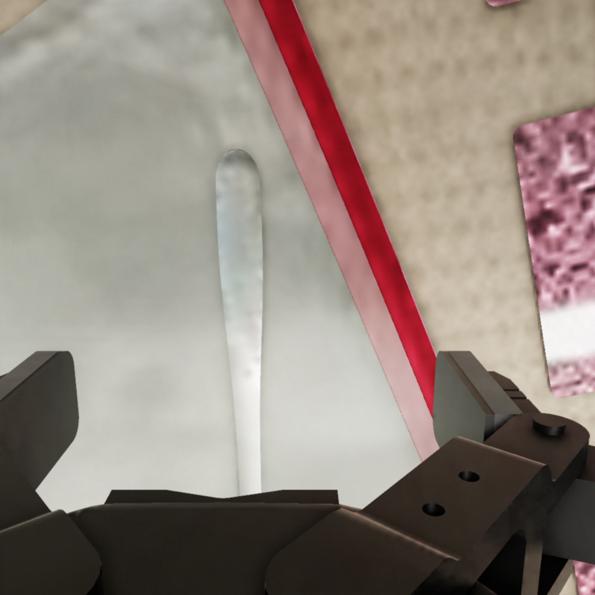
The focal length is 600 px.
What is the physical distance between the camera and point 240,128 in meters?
0.169

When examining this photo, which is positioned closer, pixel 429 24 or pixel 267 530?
pixel 267 530

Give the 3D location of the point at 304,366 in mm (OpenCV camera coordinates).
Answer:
(2, 22, 188)

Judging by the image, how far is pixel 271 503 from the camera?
78 millimetres

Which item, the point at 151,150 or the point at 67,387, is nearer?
the point at 67,387

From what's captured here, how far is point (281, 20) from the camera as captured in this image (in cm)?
16.1

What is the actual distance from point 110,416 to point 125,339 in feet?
0.090

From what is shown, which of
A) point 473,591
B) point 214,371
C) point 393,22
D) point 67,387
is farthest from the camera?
point 214,371

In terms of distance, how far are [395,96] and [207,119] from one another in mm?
54

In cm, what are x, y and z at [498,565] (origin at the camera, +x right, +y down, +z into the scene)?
(2.6, 3.5, 7.8)

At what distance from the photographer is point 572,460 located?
0.283ft

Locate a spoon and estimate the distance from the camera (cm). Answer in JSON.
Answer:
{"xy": [247, 280], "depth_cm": 17.8}

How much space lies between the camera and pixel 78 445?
7.69 inches

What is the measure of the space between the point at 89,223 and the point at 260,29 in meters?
0.073

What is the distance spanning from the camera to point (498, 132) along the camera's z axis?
17.3cm

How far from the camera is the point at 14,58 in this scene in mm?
167

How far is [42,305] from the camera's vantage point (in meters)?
0.183

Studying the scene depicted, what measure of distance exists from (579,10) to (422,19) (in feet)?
0.141
